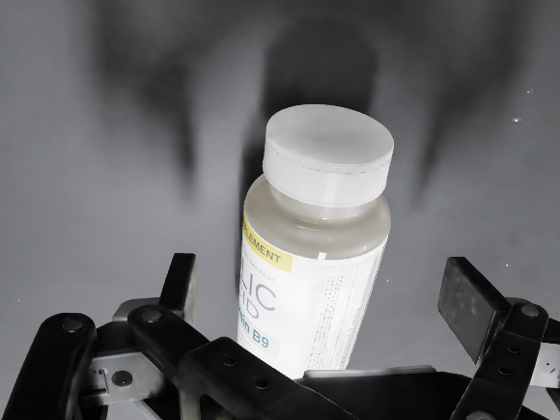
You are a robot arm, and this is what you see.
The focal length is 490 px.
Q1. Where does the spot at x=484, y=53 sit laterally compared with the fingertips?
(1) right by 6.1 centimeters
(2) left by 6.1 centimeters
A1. (1) right by 6.1 centimeters

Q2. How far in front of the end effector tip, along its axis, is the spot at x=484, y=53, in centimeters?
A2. 0.8 centimeters

